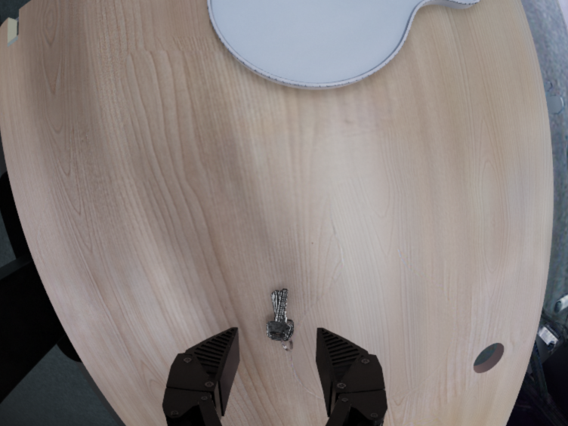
> Does the spot at (239, 50) sit beyond the 400 mm mark from the camera? Reply YES or NO.
NO
> Does the spot at (289, 19) sit beyond the 500 mm mark from the camera? Reply YES or NO.
NO
> Does the spot at (179, 390) sit beyond the 200 mm mark from the camera? Reply YES or NO.
NO
> Does the spot at (274, 10) sit beyond the 87 mm mark from the camera? Reply YES or NO.
YES
> Does the spot at (319, 35) sit beyond the 400 mm mark from the camera? Reply YES or NO.
NO
> Does the spot at (84, 389) sit beyond the 500 mm mark from the camera? Reply YES or NO.
YES
> camera to the spot at (320, 15) distance pls
[mm] Tell me briefly.
200 mm from the camera.
